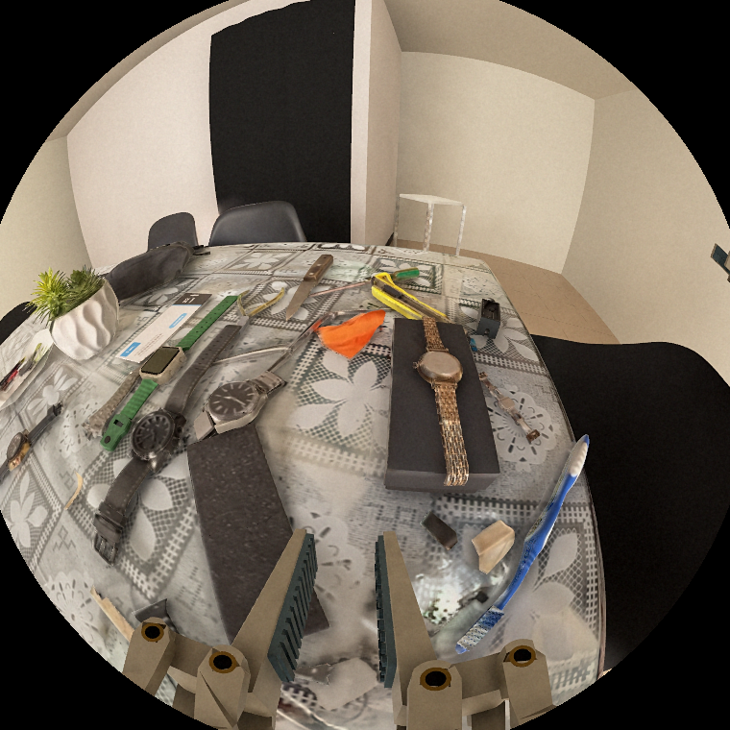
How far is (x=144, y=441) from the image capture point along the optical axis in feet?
0.506

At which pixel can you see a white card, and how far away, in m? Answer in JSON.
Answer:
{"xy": [180, 312], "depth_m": 0.320}

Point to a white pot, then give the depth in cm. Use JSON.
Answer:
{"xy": [86, 328], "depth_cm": 21.6}

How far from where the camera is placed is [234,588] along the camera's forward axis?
0.100m

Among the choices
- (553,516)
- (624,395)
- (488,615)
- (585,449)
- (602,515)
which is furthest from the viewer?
(624,395)

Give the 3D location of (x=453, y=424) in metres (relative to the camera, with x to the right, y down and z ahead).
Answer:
(0.054, 0.036, 0.155)

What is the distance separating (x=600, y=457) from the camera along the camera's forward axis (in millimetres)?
431

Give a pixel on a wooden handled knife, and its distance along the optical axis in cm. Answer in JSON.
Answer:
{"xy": [298, 298], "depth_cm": 33.4}

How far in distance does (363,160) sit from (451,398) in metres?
1.896

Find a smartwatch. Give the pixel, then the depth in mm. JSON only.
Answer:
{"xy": [151, 370], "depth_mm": 214}

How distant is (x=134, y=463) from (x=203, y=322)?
0.668ft

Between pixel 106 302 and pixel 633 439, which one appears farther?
pixel 633 439

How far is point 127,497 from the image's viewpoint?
0.119 metres

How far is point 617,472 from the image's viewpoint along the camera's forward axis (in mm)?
377

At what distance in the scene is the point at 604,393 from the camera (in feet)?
1.465

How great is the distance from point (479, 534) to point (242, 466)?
0.518 feet

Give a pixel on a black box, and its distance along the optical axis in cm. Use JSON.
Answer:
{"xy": [420, 415], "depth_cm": 16.2}

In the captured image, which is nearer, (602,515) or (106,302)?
(106,302)

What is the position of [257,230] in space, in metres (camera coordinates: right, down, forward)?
(-0.356, -0.450, 0.772)

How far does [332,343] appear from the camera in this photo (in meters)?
0.267

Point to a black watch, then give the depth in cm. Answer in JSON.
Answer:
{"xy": [152, 440], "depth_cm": 15.6}

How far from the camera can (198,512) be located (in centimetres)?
13.2

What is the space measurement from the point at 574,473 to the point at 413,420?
132mm
